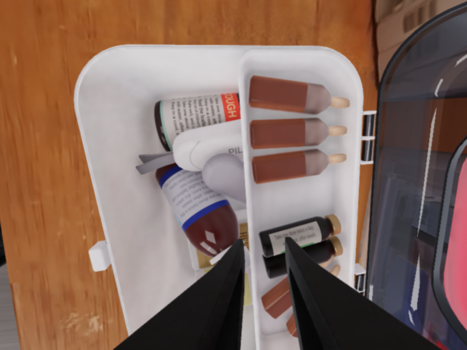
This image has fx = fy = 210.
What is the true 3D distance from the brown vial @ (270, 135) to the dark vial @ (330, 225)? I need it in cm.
7.5 cm
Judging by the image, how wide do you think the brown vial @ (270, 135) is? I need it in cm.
1.7 cm
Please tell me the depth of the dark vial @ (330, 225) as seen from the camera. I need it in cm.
14.1 cm
